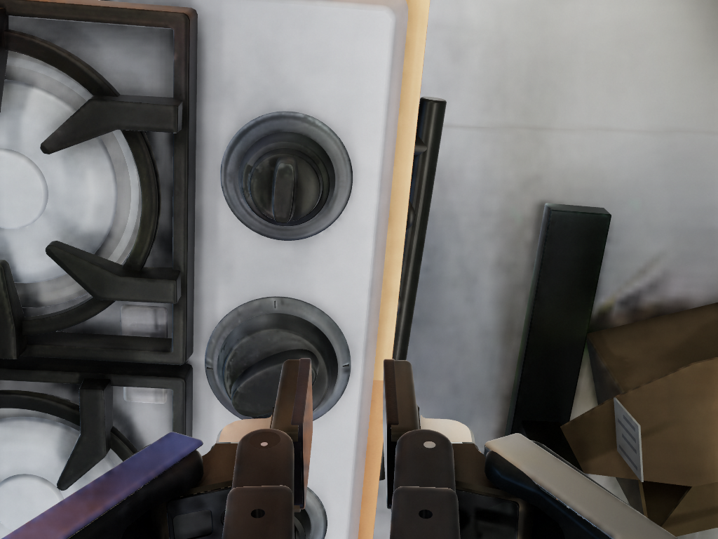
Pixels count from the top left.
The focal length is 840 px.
Prompt: Camera-wise, the spot at (411, 226) or the spot at (644, 474), which is closer?
Response: spot at (411, 226)

Prompt: Is the spot at (587, 116) more than 70 cm from where the picture was taken? (yes/no)
Response: yes

Prompt: Distance of the spot at (602, 184) from the lens, in cm?
Response: 93.3

Prompt: How much is the distance from the spot at (644, 474) to the spot at (411, 226), in cm?
Response: 60.1

Prompt: Would you say the spot at (524, 272) sits under 200 cm away from the camera? (yes/no)
Response: yes

Prompt: Verify: the spot at (408, 294) has smaller depth from the camera than the spot at (396, 104). (yes/no)
Response: no

